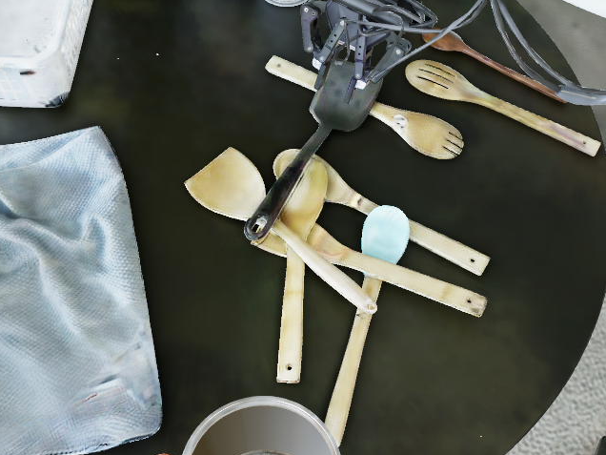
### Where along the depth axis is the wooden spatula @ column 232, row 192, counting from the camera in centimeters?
101 cm.

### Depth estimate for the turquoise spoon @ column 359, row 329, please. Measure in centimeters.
92 cm.

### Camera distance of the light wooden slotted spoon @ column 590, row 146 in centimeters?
106 cm.

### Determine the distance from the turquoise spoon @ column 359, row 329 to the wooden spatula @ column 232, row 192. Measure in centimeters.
25 cm.

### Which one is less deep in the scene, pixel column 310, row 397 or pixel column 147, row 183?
Pixel column 310, row 397.

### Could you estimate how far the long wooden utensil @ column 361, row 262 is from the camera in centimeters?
95 cm.

